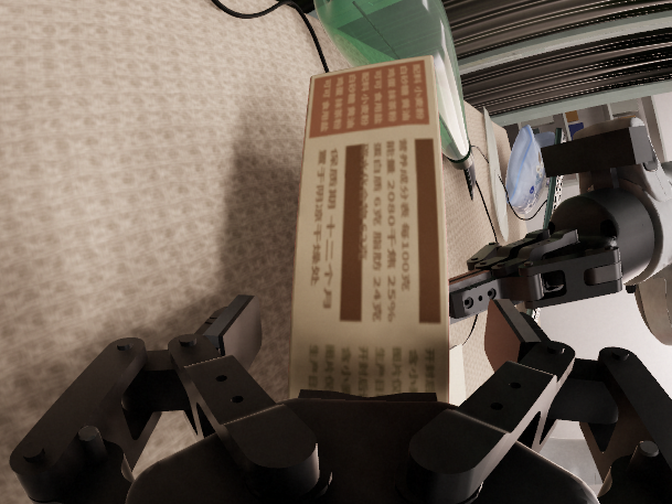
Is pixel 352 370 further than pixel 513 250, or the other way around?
pixel 513 250

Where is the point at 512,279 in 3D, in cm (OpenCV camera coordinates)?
(9.8, 1.6, 21.1)

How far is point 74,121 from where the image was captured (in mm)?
121

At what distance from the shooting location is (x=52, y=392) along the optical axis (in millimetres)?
104

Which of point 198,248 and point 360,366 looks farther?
point 198,248

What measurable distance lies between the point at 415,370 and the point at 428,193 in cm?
6.0

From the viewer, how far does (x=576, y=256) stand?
0.636ft

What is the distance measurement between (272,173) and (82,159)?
0.103 meters

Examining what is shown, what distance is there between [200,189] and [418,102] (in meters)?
0.098

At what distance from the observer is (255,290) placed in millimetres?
189

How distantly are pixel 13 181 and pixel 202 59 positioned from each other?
0.358ft

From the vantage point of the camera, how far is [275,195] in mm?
209

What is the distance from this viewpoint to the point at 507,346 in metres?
0.117

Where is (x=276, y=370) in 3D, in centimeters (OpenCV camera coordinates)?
(-2.9, 5.8, 19.2)

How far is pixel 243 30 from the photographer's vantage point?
0.658ft

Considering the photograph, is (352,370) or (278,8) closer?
(352,370)

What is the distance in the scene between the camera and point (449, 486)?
0.052 metres
